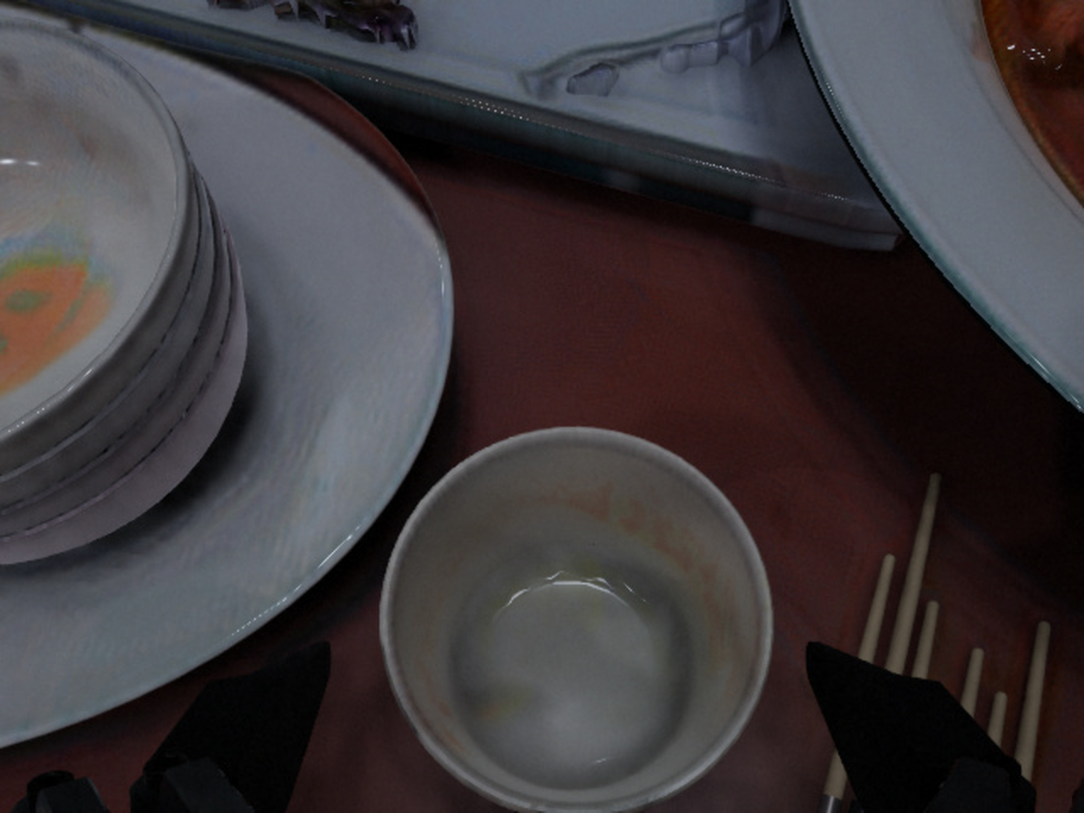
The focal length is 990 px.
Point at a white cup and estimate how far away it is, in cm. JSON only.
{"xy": [624, 674], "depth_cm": 23.7}
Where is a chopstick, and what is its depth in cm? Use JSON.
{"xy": [927, 637], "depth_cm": 24.3}
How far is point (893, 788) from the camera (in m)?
0.143
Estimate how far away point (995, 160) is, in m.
0.218
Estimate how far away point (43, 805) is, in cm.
10.9
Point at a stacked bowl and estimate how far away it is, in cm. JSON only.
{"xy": [215, 309], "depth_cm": 20.9}
